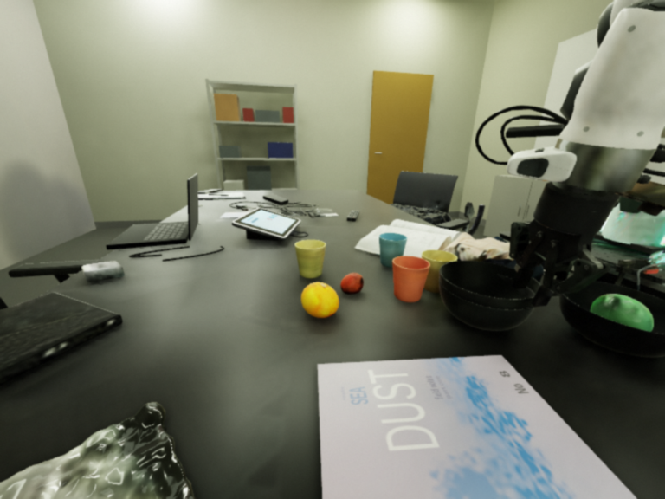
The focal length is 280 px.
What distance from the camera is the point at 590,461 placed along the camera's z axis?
278 mm

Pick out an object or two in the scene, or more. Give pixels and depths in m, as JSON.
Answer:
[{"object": "black bowl", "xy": [497, 294], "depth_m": 0.565}, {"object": "dark laptop", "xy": [128, 237], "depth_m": 0.945}, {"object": "small white charger", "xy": [97, 268], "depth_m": 0.662}, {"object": "tablet", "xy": [258, 222], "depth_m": 0.995}, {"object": "orange cup", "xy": [403, 281], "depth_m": 0.568}]

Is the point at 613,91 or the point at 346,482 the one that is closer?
the point at 346,482

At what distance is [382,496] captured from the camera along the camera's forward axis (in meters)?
0.247

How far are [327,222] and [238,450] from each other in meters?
1.029

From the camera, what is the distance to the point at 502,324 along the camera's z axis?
45.7cm

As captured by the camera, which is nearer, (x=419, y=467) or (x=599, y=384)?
(x=419, y=467)

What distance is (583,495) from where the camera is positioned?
0.249 meters

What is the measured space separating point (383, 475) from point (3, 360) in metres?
0.526

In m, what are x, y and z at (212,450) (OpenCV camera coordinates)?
(-0.128, 0.214, 0.294)

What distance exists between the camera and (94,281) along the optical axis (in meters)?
0.663

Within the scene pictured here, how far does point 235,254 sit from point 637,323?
2.928ft

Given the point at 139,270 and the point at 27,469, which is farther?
the point at 139,270

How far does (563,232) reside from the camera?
14.35 inches

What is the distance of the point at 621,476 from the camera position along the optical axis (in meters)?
0.276

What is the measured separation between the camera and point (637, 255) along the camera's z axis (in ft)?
2.564

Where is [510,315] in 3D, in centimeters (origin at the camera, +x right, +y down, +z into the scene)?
(28.7, 10.7, 44.5)

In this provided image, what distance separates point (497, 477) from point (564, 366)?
251 millimetres
